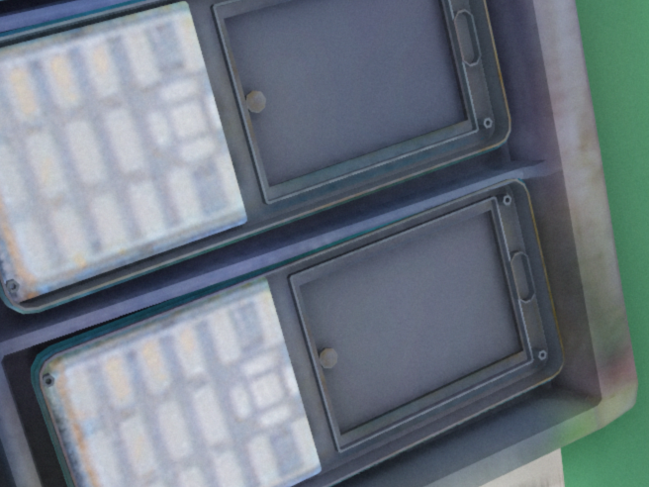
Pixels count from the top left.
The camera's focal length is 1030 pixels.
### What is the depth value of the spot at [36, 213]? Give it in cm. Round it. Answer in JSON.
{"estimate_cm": 21}

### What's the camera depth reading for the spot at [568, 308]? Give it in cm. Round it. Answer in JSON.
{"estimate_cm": 27}

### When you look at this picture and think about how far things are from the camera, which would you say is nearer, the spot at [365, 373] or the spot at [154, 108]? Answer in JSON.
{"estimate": "spot at [154, 108]"}

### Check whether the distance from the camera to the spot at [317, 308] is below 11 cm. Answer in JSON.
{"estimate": false}

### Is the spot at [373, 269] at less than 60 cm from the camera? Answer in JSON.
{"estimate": true}

